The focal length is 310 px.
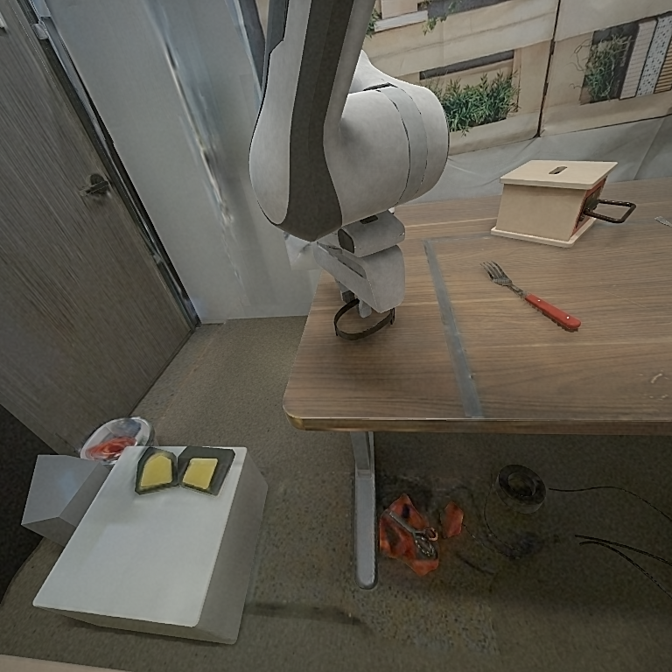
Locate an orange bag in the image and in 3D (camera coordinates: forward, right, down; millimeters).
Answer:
[421,563], at (908, 252, 672)

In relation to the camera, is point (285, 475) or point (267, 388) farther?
point (267, 388)

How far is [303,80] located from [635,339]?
0.457m

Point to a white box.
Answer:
(116, 562)

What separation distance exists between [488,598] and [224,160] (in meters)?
1.992

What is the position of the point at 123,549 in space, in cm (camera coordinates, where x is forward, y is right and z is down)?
(82.6, -57.1, 57.6)

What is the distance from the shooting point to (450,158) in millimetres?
810

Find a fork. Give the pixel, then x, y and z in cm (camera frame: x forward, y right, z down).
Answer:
[547, 309], at (42.3, 29.2, -3.7)

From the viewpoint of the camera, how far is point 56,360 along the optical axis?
1249 mm

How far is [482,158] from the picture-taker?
80.7 cm

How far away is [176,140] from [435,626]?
2.123 meters

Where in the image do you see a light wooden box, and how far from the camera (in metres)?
(529, 195), 0.568 metres

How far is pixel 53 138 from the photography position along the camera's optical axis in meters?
1.270

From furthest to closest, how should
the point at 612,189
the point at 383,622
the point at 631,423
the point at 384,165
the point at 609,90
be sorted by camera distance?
the point at 383,622
the point at 612,189
the point at 609,90
the point at 631,423
the point at 384,165

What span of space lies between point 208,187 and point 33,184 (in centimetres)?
68.3

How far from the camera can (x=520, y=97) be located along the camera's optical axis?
28.63 inches

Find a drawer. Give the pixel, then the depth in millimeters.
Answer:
(587,204), 553 millimeters

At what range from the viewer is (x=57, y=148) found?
1.282 meters

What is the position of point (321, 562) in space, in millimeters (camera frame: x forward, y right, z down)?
(974, -46, 718)

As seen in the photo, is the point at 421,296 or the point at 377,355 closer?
the point at 377,355

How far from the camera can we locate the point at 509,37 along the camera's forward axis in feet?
2.207

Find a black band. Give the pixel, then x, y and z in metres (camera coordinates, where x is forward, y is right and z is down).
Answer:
(364, 334), at (0.430, 0.040, -0.002)

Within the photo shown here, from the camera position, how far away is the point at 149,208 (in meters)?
1.716
